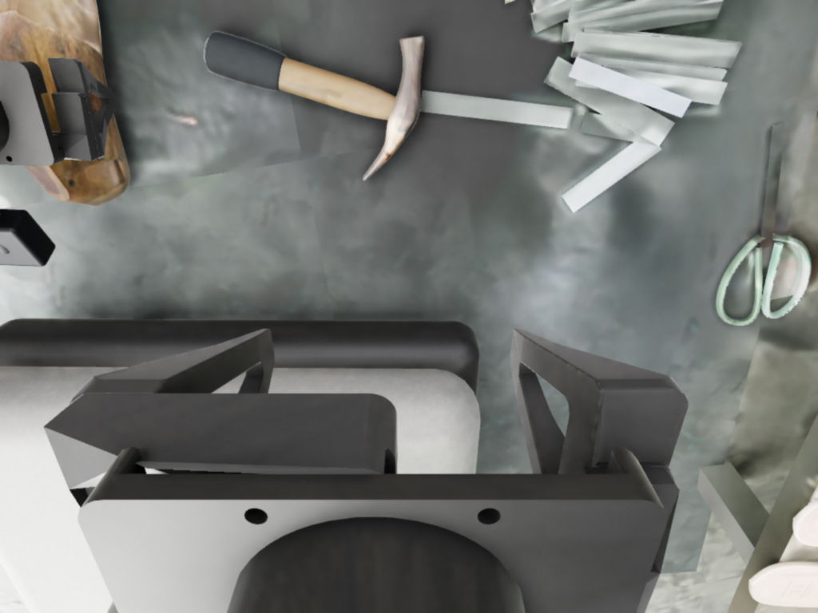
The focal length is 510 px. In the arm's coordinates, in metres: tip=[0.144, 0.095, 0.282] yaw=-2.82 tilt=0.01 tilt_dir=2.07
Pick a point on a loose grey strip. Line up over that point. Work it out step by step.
Loose grey strip: pixel (552, 119)
Where the gripper would land: (401, 157)
Offset right in the picture ≈ 0.138 m
Offset up in the picture ≈ 0.035 m
Picture right, in the arm's axes = (cos(yaw), sin(yaw)) = (cos(-2.82), sin(-2.82)) = (-0.949, -0.316)
Picture up, in the arm's axes = (-sin(yaw), cos(yaw)) = (0.316, -0.949)
Move = offset right · picture right + offset up · picture up = 0.138 · (-0.949, -0.316) + 0.035 · (0.316, -0.949) = (-0.120, -0.077) m
Target = tip + move = (0.144, 0.095) + (-0.120, -0.077) = (0.024, 0.018) m
Distance to move = √((-0.120)² + (-0.077)²) = 0.143 m
Lined up before moving (within 0.02 m)? 0.143 ≥ 0.02, so no
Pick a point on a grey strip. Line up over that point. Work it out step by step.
Grey strip: pixel (597, 128)
Where the gripper would land: (401, 157)
Offset right in the picture ≈ 0.182 m
Offset up in the picture ≈ 0.026 m
Picture right, in the arm's axes = (cos(yaw), sin(yaw)) = (cos(-2.82), sin(-2.82)) = (-0.949, -0.316)
Picture up, in the arm's axes = (-sin(yaw), cos(yaw)) = (0.316, -0.949)
Move = offset right · picture right + offset up · picture up = 0.182 · (-0.949, -0.316) + 0.026 · (0.316, -0.949) = (-0.165, -0.082) m
Target = tip + move = (0.144, 0.095) + (-0.165, -0.082) = (-0.021, 0.013) m
Distance to move = √((-0.165)² + (-0.082)²) = 0.184 m
Lined up before moving (within 0.02 m)? 0.184 ≥ 0.02, so no
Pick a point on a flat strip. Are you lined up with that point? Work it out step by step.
Flat strip: pixel (648, 92)
Where the gripper would land: (401, 157)
Offset right in the picture ≈ 0.211 m
Offset up in the picture ≈ 0.059 m
Picture right, in the arm's axes = (cos(yaw), sin(yaw)) = (cos(-2.82), sin(-2.82)) = (-0.949, -0.316)
Picture up, in the arm's axes = (-sin(yaw), cos(yaw)) = (0.316, -0.949)
Move = offset right · picture right + offset up · picture up = 0.211 · (-0.949, -0.316) + 0.059 · (0.316, -0.949) = (-0.182, -0.123) m
Target = tip + move = (0.144, 0.095) + (-0.182, -0.123) = (-0.038, -0.028) m
Distance to move = √((-0.182)² + (-0.123)²) = 0.220 m
Lined up (within 0.02 m)? 0.220 ≥ 0.02, so no
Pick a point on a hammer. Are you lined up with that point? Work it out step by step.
Hammer: pixel (311, 85)
Where the gripper would land: (401, 157)
Offset right in the picture ≈ -0.076 m
Offset up in the picture ≈ 0.065 m
Picture right, in the arm's axes = (cos(yaw), sin(yaw)) = (cos(-2.82), sin(-2.82)) = (-0.949, -0.316)
Picture up, in the arm's axes = (-sin(yaw), cos(yaw)) = (0.316, -0.949)
Move = offset right · picture right + offset up · picture up = -0.076 · (-0.949, -0.316) + 0.065 · (0.316, -0.949) = (0.093, -0.038) m
Target = tip + move = (0.144, 0.095) + (0.093, -0.038) = (0.237, 0.057) m
Distance to move = √(0.093² + (-0.038)²) = 0.100 m
Lined up (within 0.02 m)? 0.100 ≥ 0.02, so no
